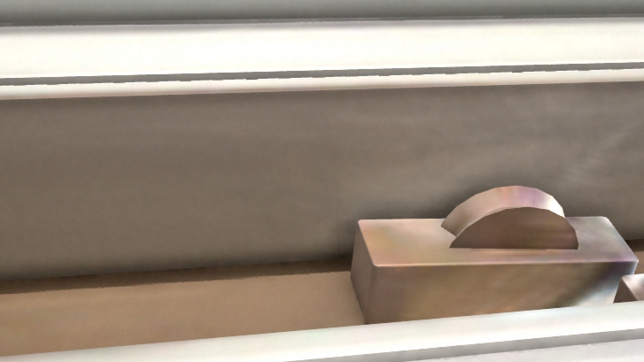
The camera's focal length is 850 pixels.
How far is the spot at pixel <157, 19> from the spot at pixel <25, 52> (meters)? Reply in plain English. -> My estimate is 0.024 metres.
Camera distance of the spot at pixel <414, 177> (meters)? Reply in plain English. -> Roughly 0.145 metres.
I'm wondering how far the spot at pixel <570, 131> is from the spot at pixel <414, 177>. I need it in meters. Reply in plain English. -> It's about 0.028 metres.
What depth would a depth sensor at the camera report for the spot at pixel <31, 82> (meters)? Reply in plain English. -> It's about 0.130 metres away.
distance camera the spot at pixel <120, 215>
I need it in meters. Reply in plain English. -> The depth is 0.138 metres.
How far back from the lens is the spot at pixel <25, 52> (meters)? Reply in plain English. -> Somewhere near 0.136 metres.
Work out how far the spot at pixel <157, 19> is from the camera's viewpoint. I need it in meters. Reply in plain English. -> It's roughly 0.149 metres from the lens.
